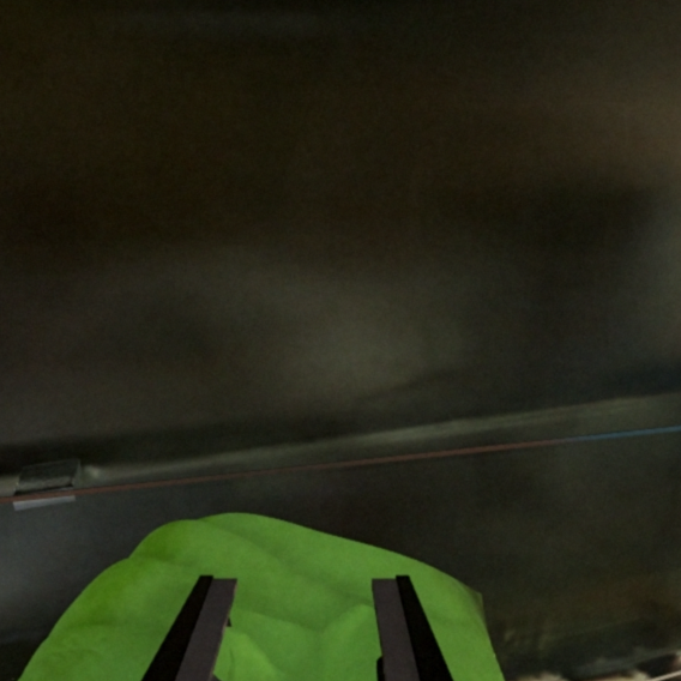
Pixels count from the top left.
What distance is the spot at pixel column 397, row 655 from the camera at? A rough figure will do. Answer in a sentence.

The camera sees the spot at pixel column 397, row 655 at a depth of 6 inches.

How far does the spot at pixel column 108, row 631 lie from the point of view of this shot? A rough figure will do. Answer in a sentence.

Measured from the camera, the spot at pixel column 108, row 631 is 7 inches away.

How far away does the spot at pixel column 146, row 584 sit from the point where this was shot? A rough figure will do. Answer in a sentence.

In this image, the depth of the spot at pixel column 146, row 584 is roughly 8 inches.

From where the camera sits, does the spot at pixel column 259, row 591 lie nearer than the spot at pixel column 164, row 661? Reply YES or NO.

NO

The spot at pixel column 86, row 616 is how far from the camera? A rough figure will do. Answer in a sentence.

The spot at pixel column 86, row 616 appears at a camera distance of 8 inches.

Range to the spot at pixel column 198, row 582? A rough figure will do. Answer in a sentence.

The spot at pixel column 198, row 582 sits 7 inches from the camera.

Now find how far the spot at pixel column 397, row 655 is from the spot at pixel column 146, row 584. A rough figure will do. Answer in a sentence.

The distance from the spot at pixel column 146, row 584 to the spot at pixel column 397, row 655 is 4 inches.

